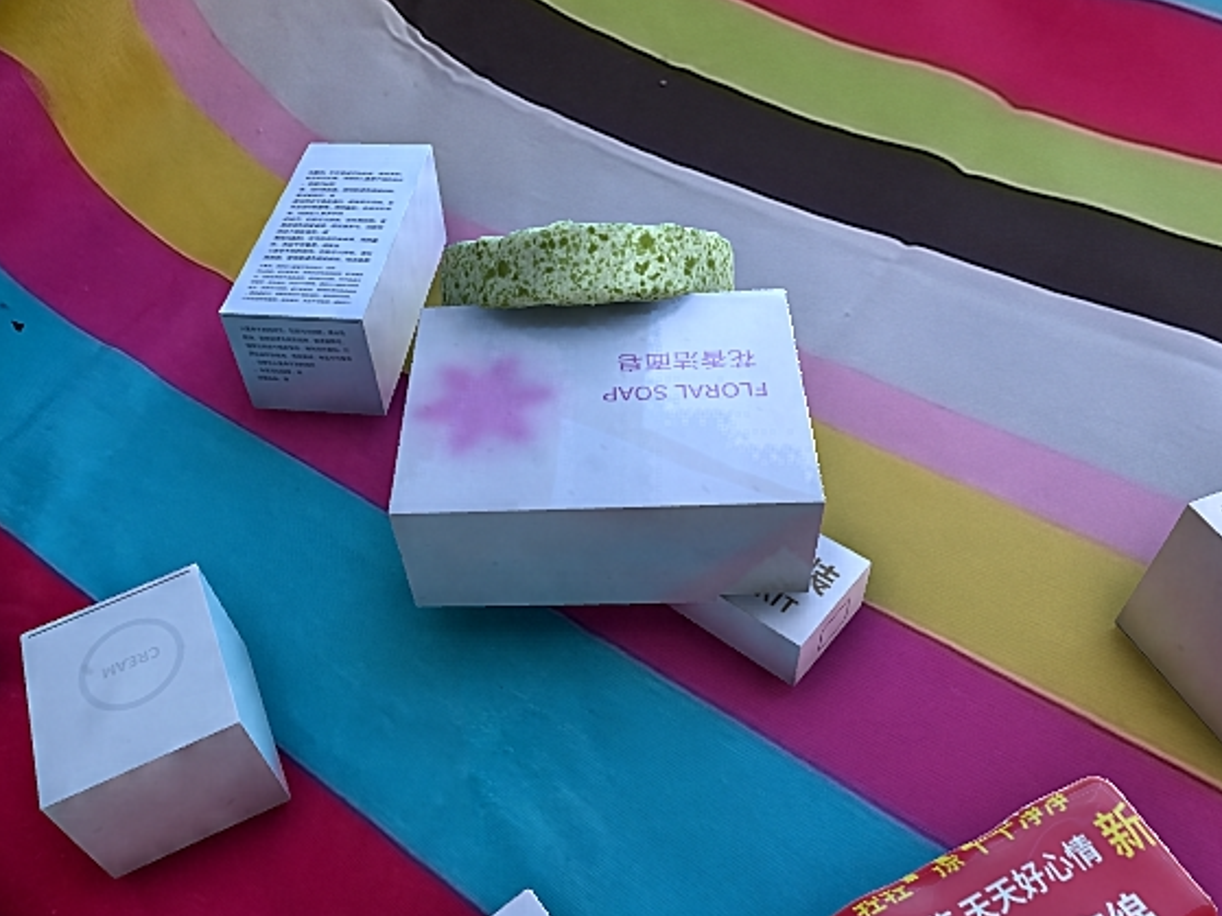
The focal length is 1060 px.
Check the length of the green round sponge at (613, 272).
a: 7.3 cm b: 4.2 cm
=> a
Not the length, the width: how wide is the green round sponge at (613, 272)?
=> 1.8 cm.
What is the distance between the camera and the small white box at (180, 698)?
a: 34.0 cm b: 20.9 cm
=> b
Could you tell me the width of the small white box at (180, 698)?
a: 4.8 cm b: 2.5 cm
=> a
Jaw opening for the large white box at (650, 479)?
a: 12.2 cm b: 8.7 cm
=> b
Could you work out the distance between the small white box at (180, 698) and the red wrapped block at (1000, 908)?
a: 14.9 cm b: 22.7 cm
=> a
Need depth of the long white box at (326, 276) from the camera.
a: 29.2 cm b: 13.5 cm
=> a
